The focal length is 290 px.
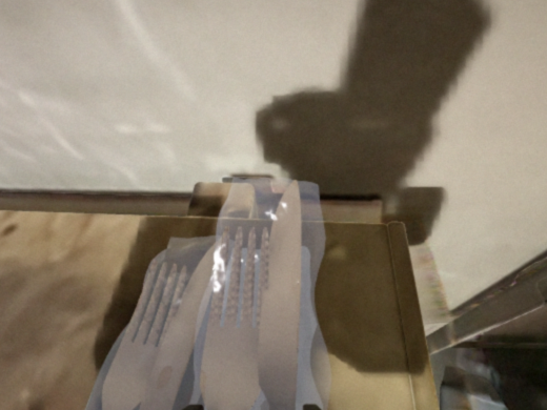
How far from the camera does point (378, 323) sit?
0.133 metres

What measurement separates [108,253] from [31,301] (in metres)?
0.041

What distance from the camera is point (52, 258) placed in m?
0.162

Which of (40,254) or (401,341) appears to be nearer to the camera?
(401,341)

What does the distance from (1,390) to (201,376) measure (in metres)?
0.103

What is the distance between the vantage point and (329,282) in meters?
0.146

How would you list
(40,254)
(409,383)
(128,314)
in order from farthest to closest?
(40,254), (128,314), (409,383)

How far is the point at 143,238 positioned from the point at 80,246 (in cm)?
3.5

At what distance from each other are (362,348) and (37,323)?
15.5 centimetres

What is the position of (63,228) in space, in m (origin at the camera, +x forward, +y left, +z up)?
(0.173, 0.121, -0.015)

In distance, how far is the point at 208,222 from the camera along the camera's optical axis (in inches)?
6.73

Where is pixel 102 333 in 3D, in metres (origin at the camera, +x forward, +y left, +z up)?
(0.137, 0.080, -0.062)

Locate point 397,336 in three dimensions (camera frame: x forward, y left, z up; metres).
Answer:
(0.129, -0.058, -0.062)

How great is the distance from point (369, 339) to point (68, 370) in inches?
5.36

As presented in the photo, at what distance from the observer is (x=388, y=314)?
0.443 ft

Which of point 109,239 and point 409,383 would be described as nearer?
point 409,383

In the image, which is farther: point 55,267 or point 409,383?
point 55,267

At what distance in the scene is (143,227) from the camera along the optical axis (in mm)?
171

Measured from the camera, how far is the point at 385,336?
12.9 cm

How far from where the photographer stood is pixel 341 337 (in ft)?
0.426

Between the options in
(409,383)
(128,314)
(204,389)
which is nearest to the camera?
(204,389)

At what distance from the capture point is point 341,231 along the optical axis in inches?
6.43

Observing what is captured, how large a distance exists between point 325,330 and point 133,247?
0.113m
